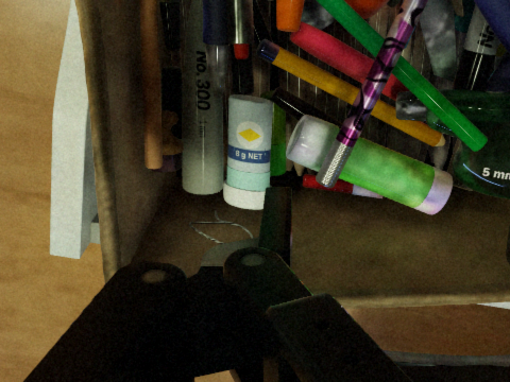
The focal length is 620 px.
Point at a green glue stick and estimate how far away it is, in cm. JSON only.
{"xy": [396, 175], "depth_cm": 25.9}
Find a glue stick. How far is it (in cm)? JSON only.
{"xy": [250, 109], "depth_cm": 25.3}
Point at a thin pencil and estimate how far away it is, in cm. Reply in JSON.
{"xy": [384, 64], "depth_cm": 22.6}
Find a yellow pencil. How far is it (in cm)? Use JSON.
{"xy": [326, 81], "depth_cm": 25.8}
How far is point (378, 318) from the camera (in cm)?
89.8
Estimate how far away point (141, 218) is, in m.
0.27
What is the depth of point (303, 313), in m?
0.10
